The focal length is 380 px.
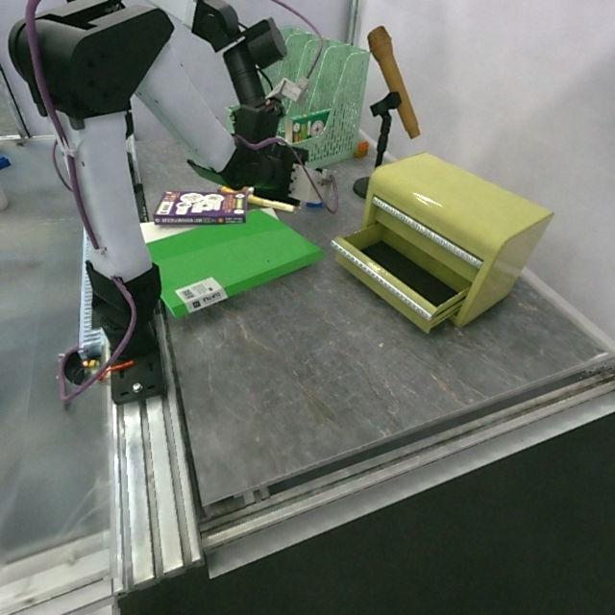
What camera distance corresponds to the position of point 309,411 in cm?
55.1

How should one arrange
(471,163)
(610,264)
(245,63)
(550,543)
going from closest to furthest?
(610,264) → (245,63) → (471,163) → (550,543)

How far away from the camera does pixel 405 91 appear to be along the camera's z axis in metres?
0.842

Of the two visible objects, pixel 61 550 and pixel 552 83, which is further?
pixel 552 83

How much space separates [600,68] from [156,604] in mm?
1483

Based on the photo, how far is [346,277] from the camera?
0.769 meters

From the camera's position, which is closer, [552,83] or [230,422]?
[230,422]

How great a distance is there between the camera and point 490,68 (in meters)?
0.815

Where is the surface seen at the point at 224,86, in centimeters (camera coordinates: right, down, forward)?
(-26.5, -70.4, 122.3)

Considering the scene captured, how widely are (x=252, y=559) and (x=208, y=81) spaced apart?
127.3 cm

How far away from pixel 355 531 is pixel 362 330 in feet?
2.538

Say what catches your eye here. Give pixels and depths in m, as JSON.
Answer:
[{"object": "brown microphone", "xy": [383, 45], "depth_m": 0.802}, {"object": "purple book", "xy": [186, 214], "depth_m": 0.828}, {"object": "yellow green drawer cabinet", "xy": [443, 213], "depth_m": 0.622}, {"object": "black microphone stand", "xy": [385, 102], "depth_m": 0.871}, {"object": "white rectangular board", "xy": [148, 235], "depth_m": 0.814}, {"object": "green folder", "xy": [192, 263], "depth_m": 0.722}]

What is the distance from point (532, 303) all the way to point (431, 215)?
295 mm

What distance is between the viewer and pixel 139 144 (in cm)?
114.8

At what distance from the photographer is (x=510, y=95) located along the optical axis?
784 mm

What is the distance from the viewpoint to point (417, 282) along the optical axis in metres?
0.736

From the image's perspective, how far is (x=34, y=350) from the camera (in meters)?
0.593

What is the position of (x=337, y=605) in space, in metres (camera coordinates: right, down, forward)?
(0.079, 0.781, 1.003)
